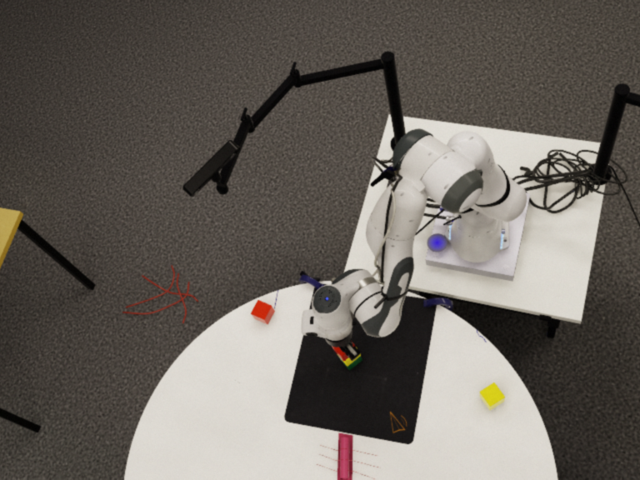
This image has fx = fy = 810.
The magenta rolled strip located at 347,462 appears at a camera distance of 7.3 ft.
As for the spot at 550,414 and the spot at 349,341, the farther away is the spot at 550,414.
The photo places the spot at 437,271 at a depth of 8.0 ft.
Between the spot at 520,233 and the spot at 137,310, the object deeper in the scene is the spot at 137,310.
